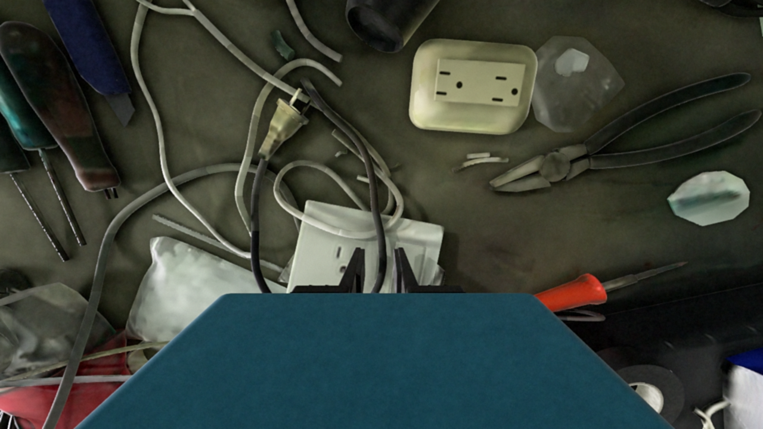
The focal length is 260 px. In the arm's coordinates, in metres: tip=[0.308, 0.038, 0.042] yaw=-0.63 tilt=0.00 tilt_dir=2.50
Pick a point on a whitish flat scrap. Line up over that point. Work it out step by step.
Whitish flat scrap: at (700, 192)
Spot straight below the gripper: (379, 259)
Error right in the image ~ 0.293 m
Error up in the image ~ 0.045 m
Image right, in the arm's axes = (cos(yaw), sin(yaw)) = (cos(-0.63), sin(-0.63)) = (0.808, -0.589)
Image up, in the arm's axes = (-sin(yaw), cos(yaw)) = (0.589, 0.808)
Move = error right * image right + error up * image up = 0.293 * (0.808, -0.589) + 0.045 * (0.589, 0.808) = (0.263, -0.136) m
Target = tip + move = (0.308, 0.038) + (0.263, -0.136) = (0.571, -0.098) m
Length of the move = sqrt(0.263**2 + (-0.136)**2) = 0.296 m
Lined up before moving (within 0.02 m)? 0.296 >= 0.02, so no
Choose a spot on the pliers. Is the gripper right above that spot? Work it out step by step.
Pliers: at (557, 169)
Spot straight below the gripper: (379, 259)
Error right in the image ~ 0.154 m
Error up in the image ~ 0.066 m
Image right, in the arm's axes = (cos(yaw), sin(yaw)) = (cos(-0.63), sin(-0.63)) = (0.808, -0.589)
Image up, in the arm's axes = (-sin(yaw), cos(yaw)) = (0.589, 0.808)
Move = error right * image right + error up * image up = 0.154 * (0.808, -0.589) + 0.066 * (0.589, 0.808) = (0.163, -0.037) m
Target = tip + move = (0.308, 0.038) + (0.163, -0.037) = (0.471, 0.001) m
Length of the move = sqrt(0.163**2 + (-0.037)**2) = 0.167 m
Lined up (within 0.02 m)? 0.167 >= 0.02, so no
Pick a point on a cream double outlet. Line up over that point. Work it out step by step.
Cream double outlet: at (447, 83)
Spot straight below the gripper: (379, 259)
Error right in the image ~ 0.050 m
Error up in the image ~ 0.130 m
Image right, in the arm's axes = (cos(yaw), sin(yaw)) = (cos(-0.63), sin(-0.63)) = (0.808, -0.589)
Image up, in the arm's axes = (-sin(yaw), cos(yaw)) = (0.589, 0.808)
Move = error right * image right + error up * image up = 0.050 * (0.808, -0.589) + 0.130 * (0.589, 0.808) = (0.117, 0.076) m
Target = tip + move = (0.308, 0.038) + (0.117, 0.076) = (0.425, 0.114) m
Length of the move = sqrt(0.117**2 + 0.076**2) = 0.140 m
Lined up before moving (within 0.02 m)? 0.140 >= 0.02, so no
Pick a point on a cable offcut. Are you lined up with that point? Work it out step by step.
Cable offcut: at (282, 45)
Spot straight below the gripper: (379, 259)
Error right in the image ~ -0.076 m
Error up in the image ~ 0.162 m
Image right, in the arm's axes = (cos(yaw), sin(yaw)) = (cos(-0.63), sin(-0.63)) = (0.808, -0.589)
Image up, in the arm's axes = (-sin(yaw), cos(yaw)) = (0.589, 0.808)
Move = error right * image right + error up * image up = -0.076 * (0.808, -0.589) + 0.162 * (0.589, 0.808) = (0.034, 0.176) m
Target = tip + move = (0.308, 0.038) + (0.034, 0.176) = (0.342, 0.214) m
Length of the move = sqrt(0.034**2 + 0.176**2) = 0.179 m
Lined up (within 0.02 m)? 0.179 >= 0.02, so no
